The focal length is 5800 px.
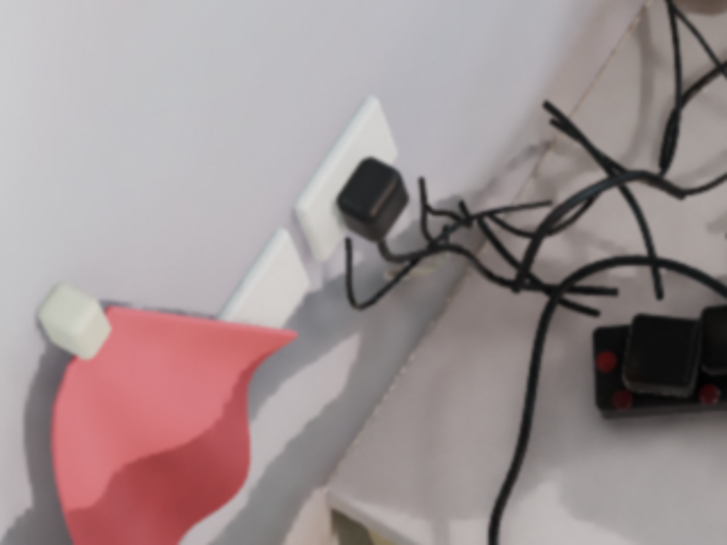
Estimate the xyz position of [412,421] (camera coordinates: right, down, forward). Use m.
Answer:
(0.032, 0.098, 3.811)

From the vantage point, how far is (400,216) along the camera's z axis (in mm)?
3680

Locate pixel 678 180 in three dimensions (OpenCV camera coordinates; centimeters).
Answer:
(20.9, -6.1, 384.7)

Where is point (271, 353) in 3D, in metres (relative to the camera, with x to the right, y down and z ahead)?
(-0.056, 0.049, 3.534)

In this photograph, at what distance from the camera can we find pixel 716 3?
12.768 ft

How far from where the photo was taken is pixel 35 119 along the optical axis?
3101 millimetres

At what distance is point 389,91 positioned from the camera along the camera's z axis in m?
3.553

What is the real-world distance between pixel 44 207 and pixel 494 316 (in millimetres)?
712

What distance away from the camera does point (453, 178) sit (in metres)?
3.731

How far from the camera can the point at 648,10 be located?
3.897 m

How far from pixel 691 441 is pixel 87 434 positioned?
0.586 m

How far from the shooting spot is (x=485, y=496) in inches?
148.95

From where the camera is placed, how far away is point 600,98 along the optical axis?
12.723ft

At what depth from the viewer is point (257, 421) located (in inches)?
142.99
